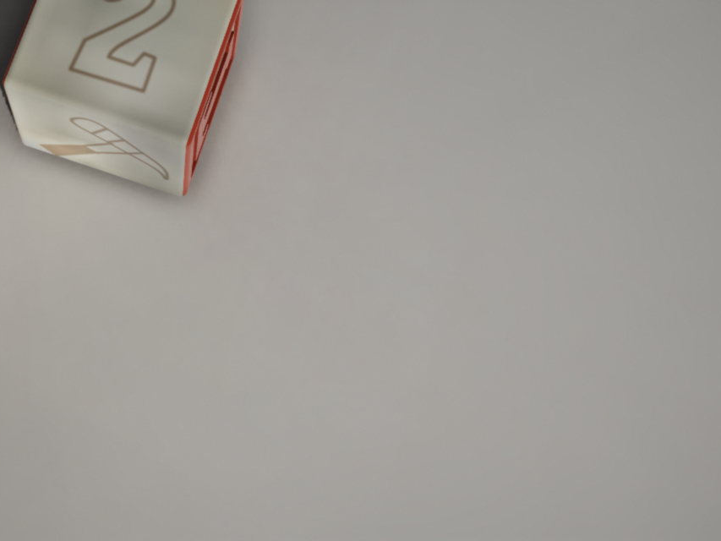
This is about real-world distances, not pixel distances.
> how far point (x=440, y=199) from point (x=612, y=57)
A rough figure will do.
About 0.05 metres
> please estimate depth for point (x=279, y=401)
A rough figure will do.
About 0.22 metres
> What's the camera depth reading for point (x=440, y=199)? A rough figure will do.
About 0.23 metres
